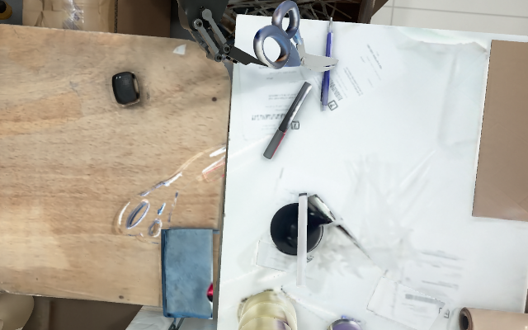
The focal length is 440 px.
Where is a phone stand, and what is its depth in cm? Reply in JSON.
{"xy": [294, 233], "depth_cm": 72.5}
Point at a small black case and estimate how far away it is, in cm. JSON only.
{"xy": [122, 80], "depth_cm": 69.6}
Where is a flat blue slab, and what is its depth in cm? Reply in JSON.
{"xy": [181, 275], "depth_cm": 73.6}
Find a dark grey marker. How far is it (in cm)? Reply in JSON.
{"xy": [286, 124], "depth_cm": 69.6}
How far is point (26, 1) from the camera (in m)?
1.058
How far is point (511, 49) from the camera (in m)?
0.682
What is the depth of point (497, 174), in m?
0.705
